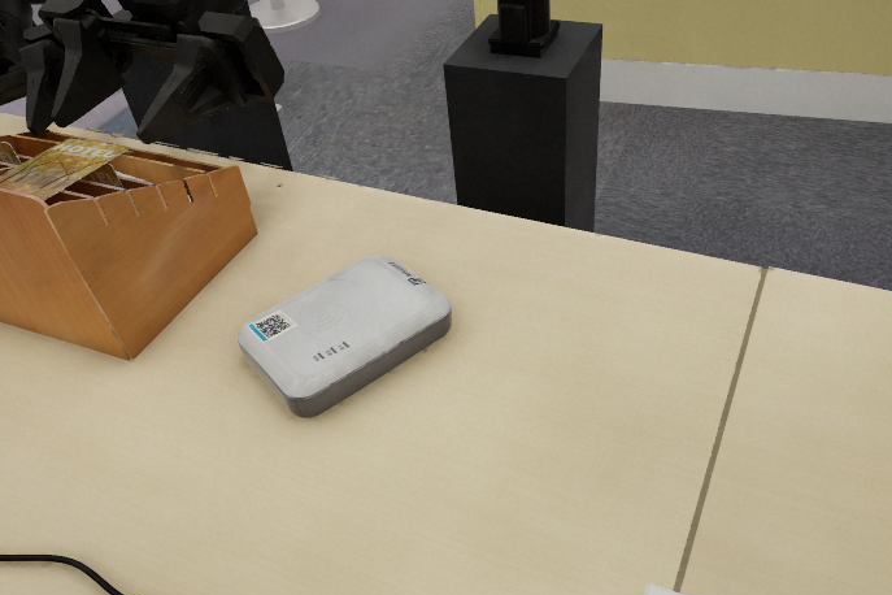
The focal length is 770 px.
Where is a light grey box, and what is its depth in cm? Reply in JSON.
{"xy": [379, 325], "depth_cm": 49.9}
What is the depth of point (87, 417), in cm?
49.6
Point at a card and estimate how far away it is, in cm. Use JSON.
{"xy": [75, 164], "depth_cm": 50.7}
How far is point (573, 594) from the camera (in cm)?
38.4
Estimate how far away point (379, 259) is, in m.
0.550
